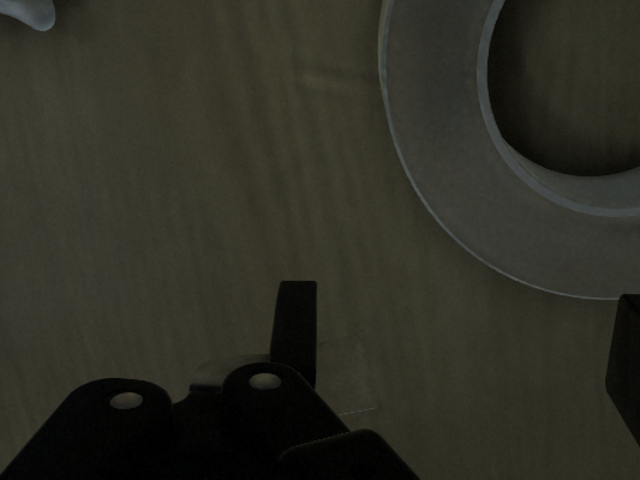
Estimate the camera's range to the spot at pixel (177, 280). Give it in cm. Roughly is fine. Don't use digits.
twenty-eight centimetres
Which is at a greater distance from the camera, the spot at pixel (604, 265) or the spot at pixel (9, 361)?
the spot at pixel (9, 361)
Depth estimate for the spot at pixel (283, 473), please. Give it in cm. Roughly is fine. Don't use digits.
ten centimetres
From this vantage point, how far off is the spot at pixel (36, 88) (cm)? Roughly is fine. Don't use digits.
twenty-six centimetres
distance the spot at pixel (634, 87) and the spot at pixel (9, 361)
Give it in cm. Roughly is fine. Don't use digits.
twenty-two centimetres
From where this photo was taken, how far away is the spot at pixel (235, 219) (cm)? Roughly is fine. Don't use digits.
twenty-seven centimetres
